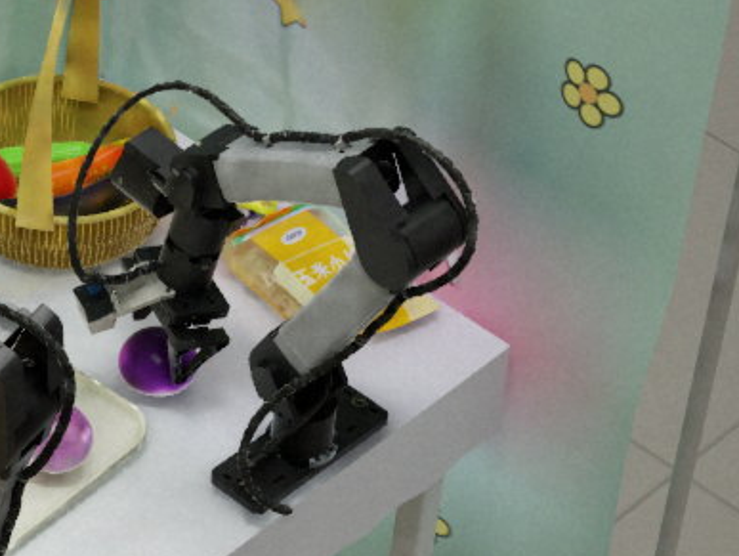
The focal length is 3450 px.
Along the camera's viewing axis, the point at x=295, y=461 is 3.42 m out.
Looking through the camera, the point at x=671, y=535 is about 3.70 m away.
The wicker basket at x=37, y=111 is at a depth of 3.50 m.
